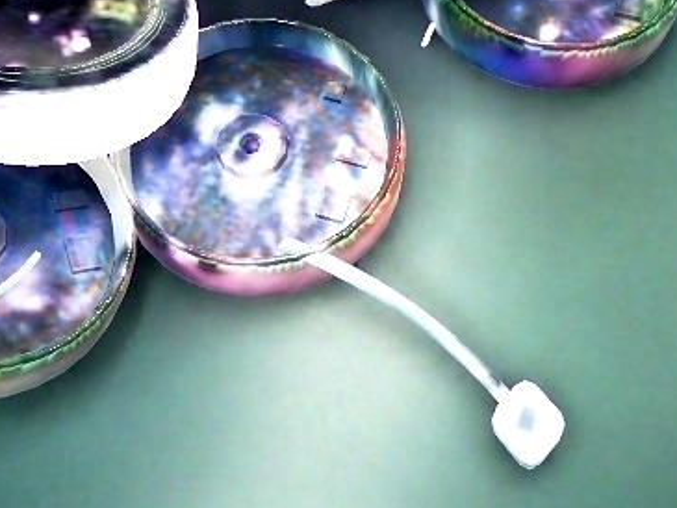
Query: How far from the camera would you say the point at x=301, y=329 is? Tell me briefly.
Result: Close to 21.8cm.
Query: From the camera, how far is the point at x=245, y=221? Answer in a sentence.
Result: It's 21.7cm away.
Query: What is the depth value of the point at x=227, y=97? Tell me briefly.
Result: Roughly 23.0cm from the viewpoint.
Query: how far away is the point at x=379, y=342 from the camera in this shot
Answer in a sentence.
Result: It's about 21.7cm away.
Query: What's the length of the vector from the point at x=653, y=497 to the point at x=245, y=221? Tell me briefly.
Result: About 9.9cm.
